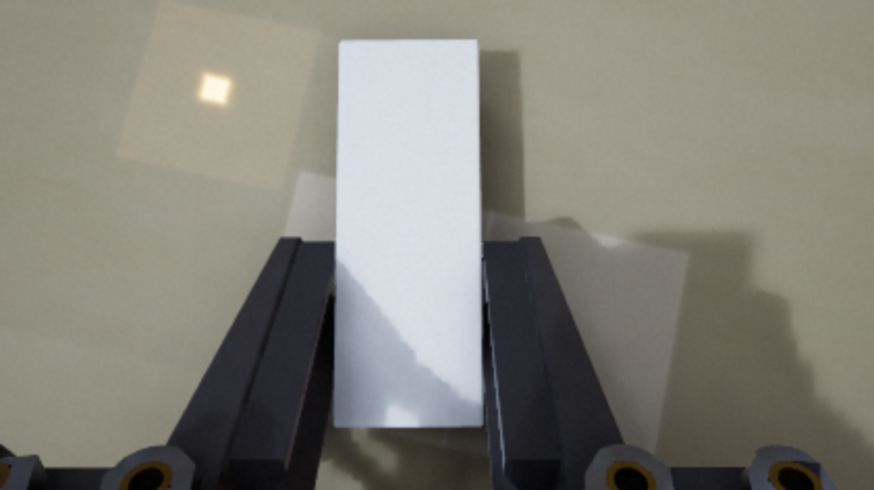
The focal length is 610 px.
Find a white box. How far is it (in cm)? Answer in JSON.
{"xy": [403, 227], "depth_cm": 12.4}
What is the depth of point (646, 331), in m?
0.15
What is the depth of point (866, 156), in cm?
15.5
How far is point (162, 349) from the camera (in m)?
0.15
